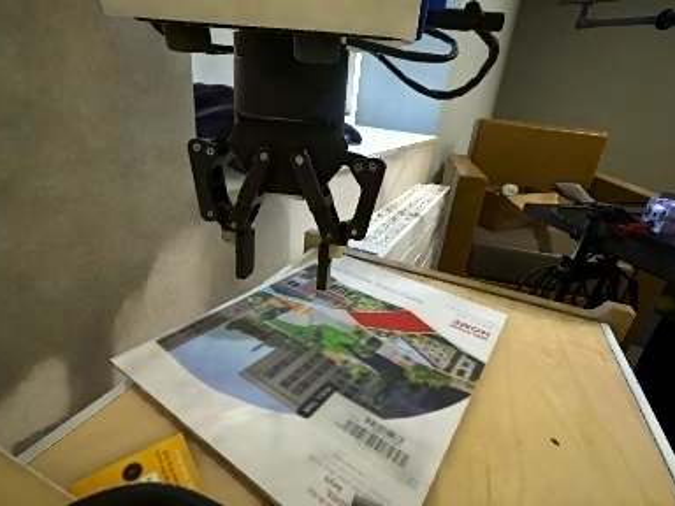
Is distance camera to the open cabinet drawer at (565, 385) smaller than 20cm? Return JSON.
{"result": false}
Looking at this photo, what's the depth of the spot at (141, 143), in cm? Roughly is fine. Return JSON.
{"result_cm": 32}
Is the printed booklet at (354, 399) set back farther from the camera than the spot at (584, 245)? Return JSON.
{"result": false}
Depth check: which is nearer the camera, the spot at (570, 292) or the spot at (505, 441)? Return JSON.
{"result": "spot at (505, 441)"}
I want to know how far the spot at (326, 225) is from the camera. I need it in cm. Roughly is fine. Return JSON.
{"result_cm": 25}
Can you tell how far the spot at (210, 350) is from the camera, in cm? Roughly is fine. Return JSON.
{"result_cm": 28}
